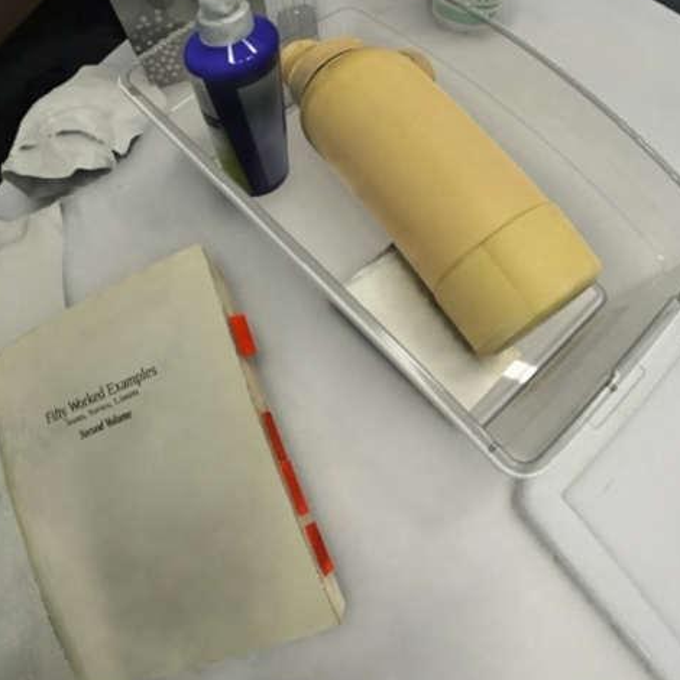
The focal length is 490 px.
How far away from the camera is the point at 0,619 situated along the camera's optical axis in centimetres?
23.4

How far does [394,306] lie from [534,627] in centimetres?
23.4

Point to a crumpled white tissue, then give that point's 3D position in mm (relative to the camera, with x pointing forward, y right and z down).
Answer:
(47, 136), at (324, -233, -172)

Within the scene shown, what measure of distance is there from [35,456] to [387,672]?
10.57 inches

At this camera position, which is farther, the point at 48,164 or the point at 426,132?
the point at 48,164

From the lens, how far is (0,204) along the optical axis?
14.72 inches

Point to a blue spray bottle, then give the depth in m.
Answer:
(258, 141), 0.282 m

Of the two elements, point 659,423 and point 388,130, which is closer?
point 388,130

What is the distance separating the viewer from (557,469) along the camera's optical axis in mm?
278

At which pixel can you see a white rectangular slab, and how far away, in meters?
[660,459], 0.280 meters

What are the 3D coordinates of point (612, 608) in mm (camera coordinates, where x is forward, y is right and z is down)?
(250, 180, 171)

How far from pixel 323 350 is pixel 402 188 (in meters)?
0.117

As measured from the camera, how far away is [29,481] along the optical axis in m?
0.264

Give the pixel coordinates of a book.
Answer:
[170, 415]

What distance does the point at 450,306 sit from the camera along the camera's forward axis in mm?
268

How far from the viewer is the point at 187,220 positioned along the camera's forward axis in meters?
0.352

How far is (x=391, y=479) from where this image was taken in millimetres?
294

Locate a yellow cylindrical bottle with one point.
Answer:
(427, 161)

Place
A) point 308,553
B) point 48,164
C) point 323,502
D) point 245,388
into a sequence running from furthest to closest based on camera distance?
point 48,164 > point 323,502 > point 245,388 > point 308,553

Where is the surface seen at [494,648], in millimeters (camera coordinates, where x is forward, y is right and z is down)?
(260, 100, 198)

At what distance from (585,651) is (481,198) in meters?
0.300

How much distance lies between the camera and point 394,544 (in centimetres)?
28.3
